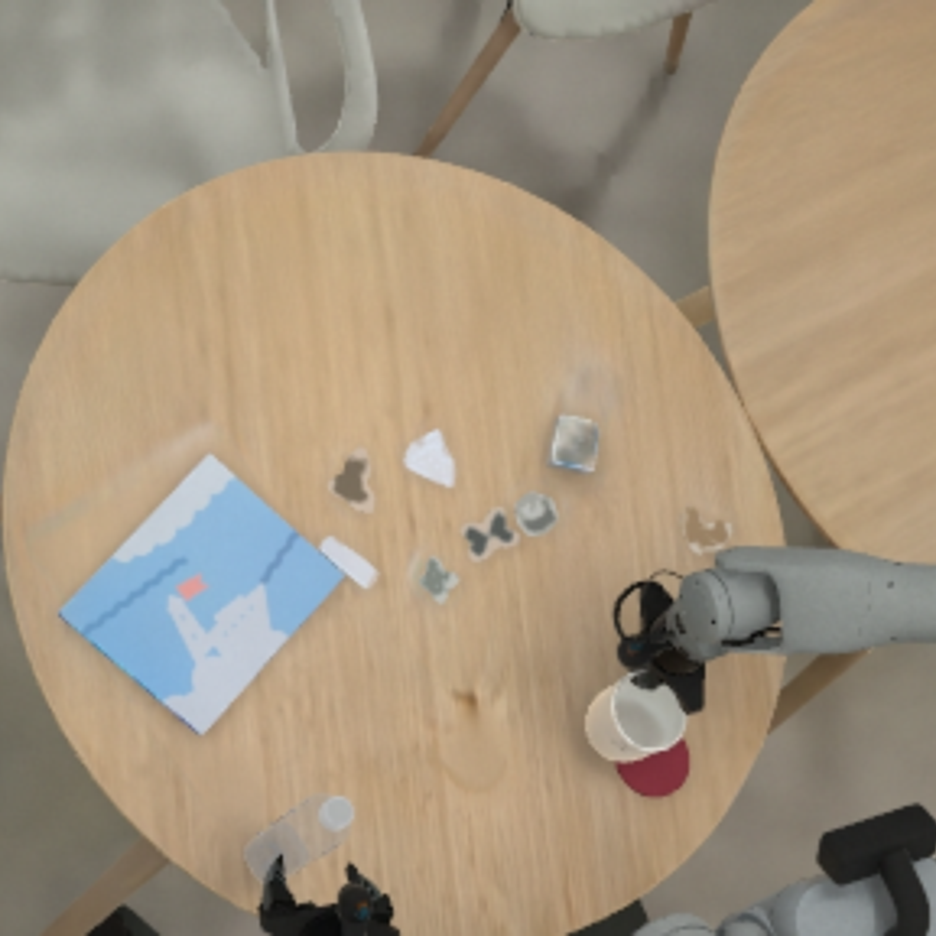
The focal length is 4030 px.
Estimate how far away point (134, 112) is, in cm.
498.7
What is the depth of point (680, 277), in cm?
571.9
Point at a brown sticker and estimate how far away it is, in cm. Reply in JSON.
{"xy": [349, 479], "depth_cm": 453.6}
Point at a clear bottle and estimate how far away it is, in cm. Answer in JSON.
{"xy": [287, 836], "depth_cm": 422.1}
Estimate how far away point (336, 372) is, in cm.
457.5
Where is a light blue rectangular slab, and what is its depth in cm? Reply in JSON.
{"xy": [238, 573], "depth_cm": 444.8}
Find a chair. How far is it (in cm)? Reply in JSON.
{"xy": [550, 17], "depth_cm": 523.5}
